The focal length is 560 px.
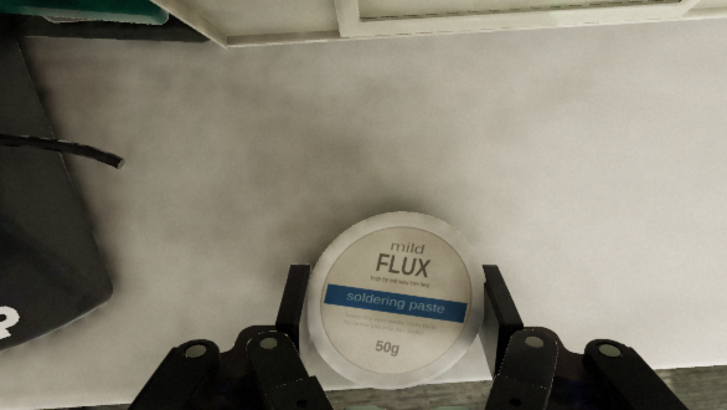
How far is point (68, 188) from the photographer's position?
0.206 metres

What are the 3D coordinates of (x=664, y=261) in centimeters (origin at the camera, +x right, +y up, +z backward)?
(11.3, -2.1, -20.8)

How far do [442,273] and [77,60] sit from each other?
16.2 centimetres

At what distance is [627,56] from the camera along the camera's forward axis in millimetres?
213

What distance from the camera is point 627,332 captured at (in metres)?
0.207

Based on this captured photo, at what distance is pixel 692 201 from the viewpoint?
0.686 feet

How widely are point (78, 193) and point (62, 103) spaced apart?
35 millimetres

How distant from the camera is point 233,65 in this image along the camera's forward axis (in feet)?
0.705

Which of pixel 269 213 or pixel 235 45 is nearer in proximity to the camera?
pixel 235 45

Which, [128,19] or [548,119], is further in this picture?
[548,119]

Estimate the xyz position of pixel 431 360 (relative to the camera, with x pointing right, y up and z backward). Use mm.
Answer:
(21, -49, -177)

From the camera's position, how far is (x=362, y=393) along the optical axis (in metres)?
1.552

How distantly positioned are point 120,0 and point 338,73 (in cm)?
7.9

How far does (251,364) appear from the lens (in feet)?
0.479

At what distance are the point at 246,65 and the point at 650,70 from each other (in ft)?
0.511

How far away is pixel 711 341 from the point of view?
0.676 feet

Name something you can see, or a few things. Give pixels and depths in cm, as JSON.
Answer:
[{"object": "short white cylinder", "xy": [421, 305], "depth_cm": 17.8}]
